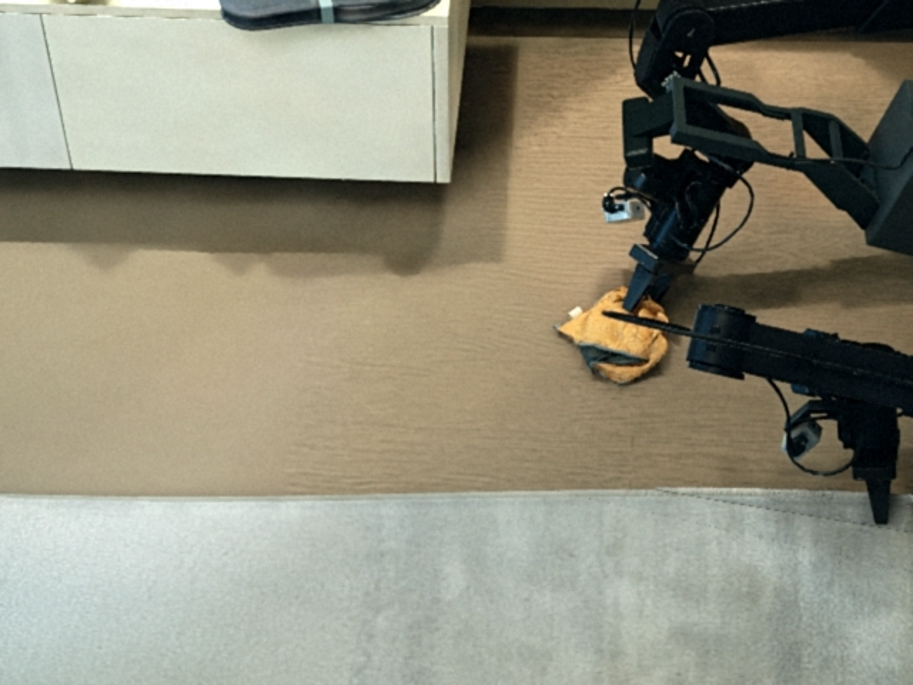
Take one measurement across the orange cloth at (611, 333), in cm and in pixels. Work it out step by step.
Physical span: about 11.3 cm
Opposite edges: (590, 309), (645, 372)
Apparent span = sqrt((645 - 590)^2 + (372 - 309)^2) = 84 px
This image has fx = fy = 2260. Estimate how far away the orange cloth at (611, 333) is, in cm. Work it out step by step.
Distance from the camera = focal length * physical span / apparent span = 2260 * 11.3 / 84 = 304.0 cm
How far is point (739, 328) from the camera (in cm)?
229.7
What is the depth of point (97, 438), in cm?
288.3
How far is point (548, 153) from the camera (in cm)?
319.6
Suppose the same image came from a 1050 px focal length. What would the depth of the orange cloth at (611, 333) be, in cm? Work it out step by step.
Distance from the camera = focal length * physical span / apparent span = 1050 * 11.3 / 84 = 141.2 cm
